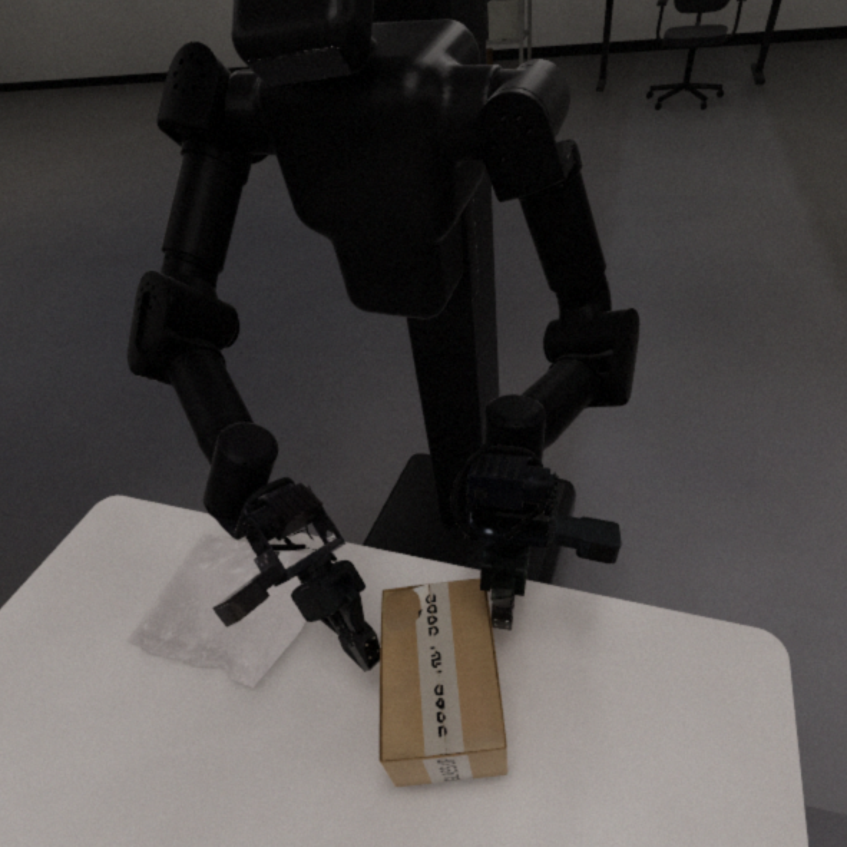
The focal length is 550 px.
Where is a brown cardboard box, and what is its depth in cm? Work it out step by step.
Pixel: (429, 730)
Edge pixels: (424, 585), (446, 782)
Size in the image = √((446 - 424)² + (782 - 585)²) = 198 px
True size ≈ 23.9 cm
Distance from the camera = focal length × true size / size in the image = 550 × 23.9 / 198 = 66.4 cm
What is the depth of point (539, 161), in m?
0.632
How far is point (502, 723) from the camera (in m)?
0.621
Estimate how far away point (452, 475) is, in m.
1.476
